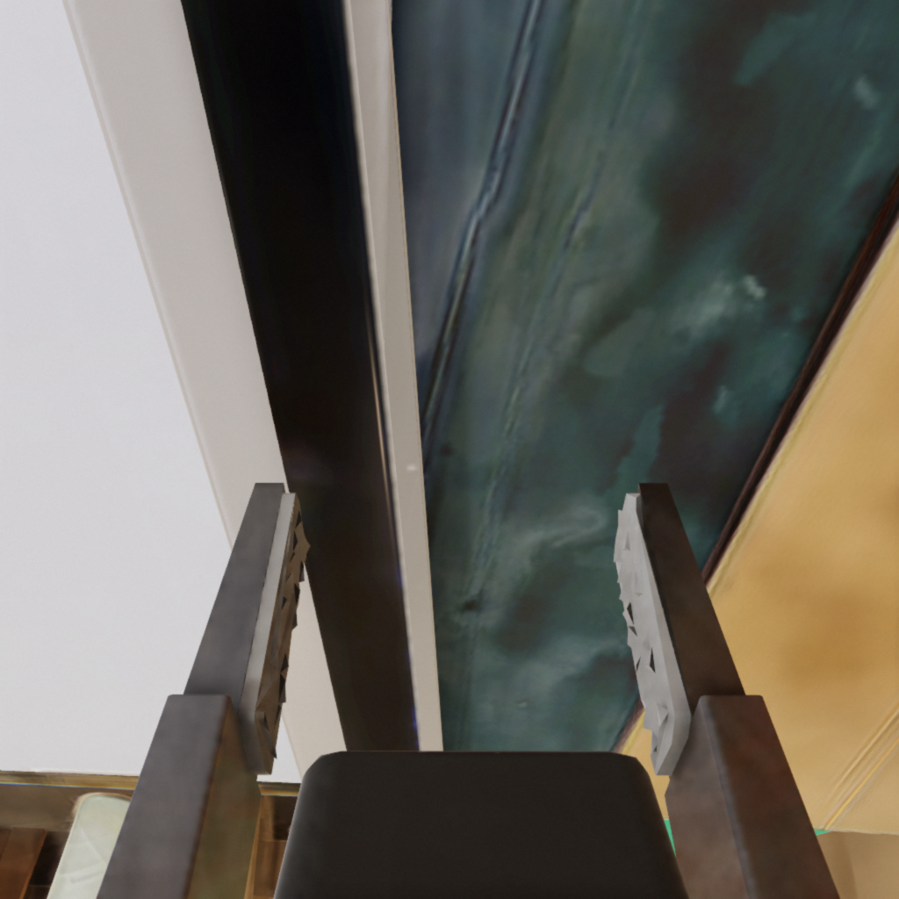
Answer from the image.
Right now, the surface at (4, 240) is 12.3 cm from the gripper tips.
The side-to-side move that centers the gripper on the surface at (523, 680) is 2.4 cm right.
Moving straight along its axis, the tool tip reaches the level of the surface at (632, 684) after 7.6 cm.
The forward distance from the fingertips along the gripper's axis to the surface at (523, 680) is 7.6 cm.
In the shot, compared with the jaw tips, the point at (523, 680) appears lower.
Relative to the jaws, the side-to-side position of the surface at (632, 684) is 6.3 cm right.
